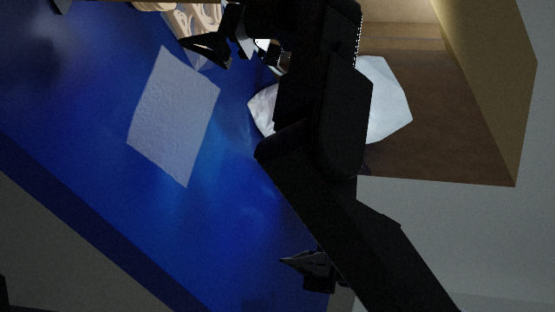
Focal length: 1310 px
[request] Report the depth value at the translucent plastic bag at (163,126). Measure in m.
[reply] 2.10 metres
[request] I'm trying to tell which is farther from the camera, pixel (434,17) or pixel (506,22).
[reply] pixel (506,22)
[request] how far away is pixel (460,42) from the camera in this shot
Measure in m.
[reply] 2.34 metres
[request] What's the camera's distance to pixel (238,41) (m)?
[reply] 1.82 metres
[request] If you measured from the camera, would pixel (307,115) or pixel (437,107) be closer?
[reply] pixel (307,115)
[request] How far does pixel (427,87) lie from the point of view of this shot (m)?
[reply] 2.45 metres
